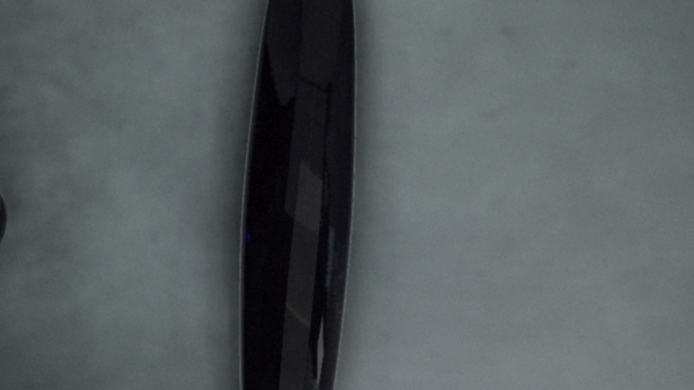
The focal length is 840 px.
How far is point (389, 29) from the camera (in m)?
0.131
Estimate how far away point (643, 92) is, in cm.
13.6
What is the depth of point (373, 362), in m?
0.164
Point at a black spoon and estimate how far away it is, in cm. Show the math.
Position in the image: (296, 34)
Edge pixels: (241, 226), (351, 232)
Size in the image = sqrt((351 - 241)^2 + (232 - 226)^2) = 110 px
Real size: about 1.8 cm
Distance = focal length * real size / size in the image = 840 * 1.8 / 110 = 13.7 cm
